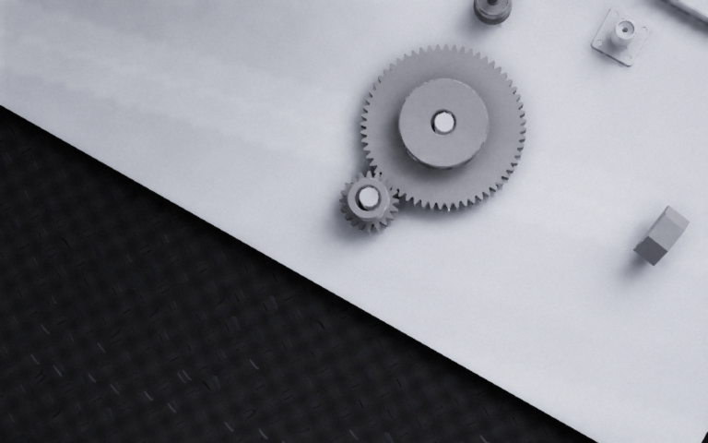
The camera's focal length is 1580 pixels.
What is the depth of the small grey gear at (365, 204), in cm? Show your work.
True size: about 1.9 cm
Opposite edges: (351, 219), (387, 183)
Size in the image = sqrt((387 - 351)^2 + (219 - 183)^2) = 51 px
Depth = focal length * true size / size in the image = 1580 * 1.9 / 51 = 58.9 cm
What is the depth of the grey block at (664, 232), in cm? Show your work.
True size: about 2.1 cm
Opposite edges: (644, 258), (679, 214)
Size in the image = sqrt((679 - 644)^2 + (258 - 214)^2) = 56 px
Depth = focal length * true size / size in the image = 1580 * 2.1 / 56 = 59.2 cm
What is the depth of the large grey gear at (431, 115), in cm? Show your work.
True size: about 6.3 cm
Opposite edges: (383, 69), (503, 183)
Size in the image = sqrt((503 - 383)^2 + (183 - 69)^2) = 166 px
Depth = focal length * true size / size in the image = 1580 * 6.3 / 166 = 60.0 cm
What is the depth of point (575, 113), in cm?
60.4
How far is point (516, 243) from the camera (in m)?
0.60
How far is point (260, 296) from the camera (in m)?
0.61
